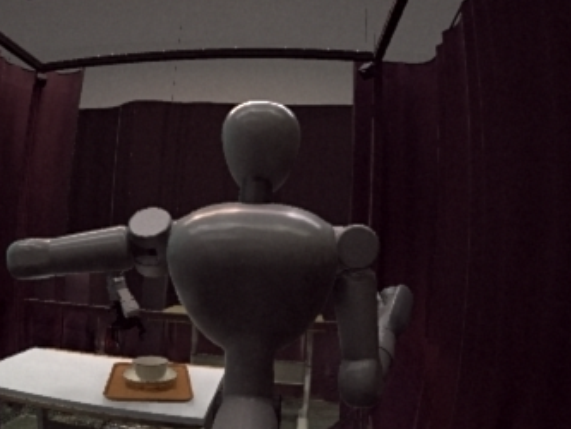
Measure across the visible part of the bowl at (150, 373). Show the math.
Physical span ~ 10.2 cm
Edge pixels: (133, 369), (166, 369)
Span in the image = 166 - 133 = 33 px
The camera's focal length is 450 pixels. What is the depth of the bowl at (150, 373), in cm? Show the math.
Distance = focal length * physical span / span in the image = 450 * 10.2 / 33 = 139.1 cm
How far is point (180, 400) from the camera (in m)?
1.209
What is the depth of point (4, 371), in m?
1.279
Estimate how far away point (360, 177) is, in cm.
239.5
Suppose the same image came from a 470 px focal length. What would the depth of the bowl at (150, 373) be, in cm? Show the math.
Distance = focal length * physical span / span in the image = 470 * 10.2 / 33 = 145.3 cm
